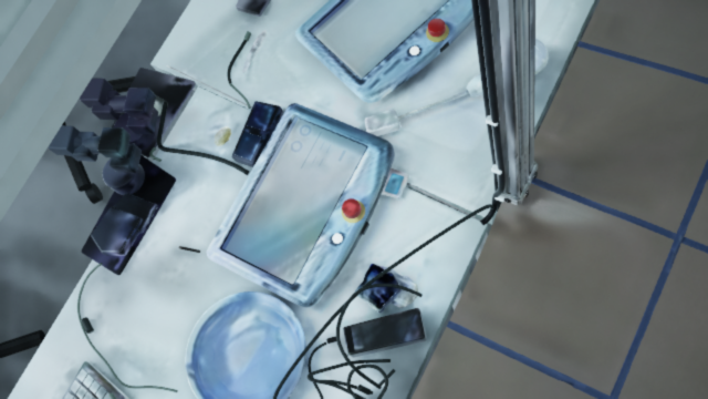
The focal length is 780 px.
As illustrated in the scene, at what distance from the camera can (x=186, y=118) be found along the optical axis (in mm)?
1420

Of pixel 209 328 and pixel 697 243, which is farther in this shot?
pixel 209 328

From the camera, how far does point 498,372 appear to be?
3.524 feet

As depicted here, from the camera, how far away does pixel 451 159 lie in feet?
4.215

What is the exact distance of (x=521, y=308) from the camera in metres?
1.097

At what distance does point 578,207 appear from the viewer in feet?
3.706

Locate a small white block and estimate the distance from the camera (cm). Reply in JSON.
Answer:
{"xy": [378, 124], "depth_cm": 130.7}

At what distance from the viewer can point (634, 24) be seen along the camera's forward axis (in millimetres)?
1209

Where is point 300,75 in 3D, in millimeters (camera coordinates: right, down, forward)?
(-96, -220, 1400)

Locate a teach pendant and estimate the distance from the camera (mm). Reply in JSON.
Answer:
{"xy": [287, 214], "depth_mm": 1279}

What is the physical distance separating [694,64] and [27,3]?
44.16 inches

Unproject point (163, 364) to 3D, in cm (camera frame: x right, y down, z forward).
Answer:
(-30.9, 26.6, 126.8)

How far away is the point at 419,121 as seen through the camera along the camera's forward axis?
132.0 cm

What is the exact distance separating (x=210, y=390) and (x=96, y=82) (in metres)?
0.557

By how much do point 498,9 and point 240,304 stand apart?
727 mm

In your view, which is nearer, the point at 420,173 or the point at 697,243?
the point at 697,243

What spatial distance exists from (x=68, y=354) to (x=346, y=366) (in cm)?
47.9

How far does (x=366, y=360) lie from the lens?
3.863 feet

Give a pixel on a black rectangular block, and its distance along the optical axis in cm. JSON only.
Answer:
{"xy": [383, 330], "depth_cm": 118.2}

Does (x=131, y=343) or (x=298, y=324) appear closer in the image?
(x=298, y=324)
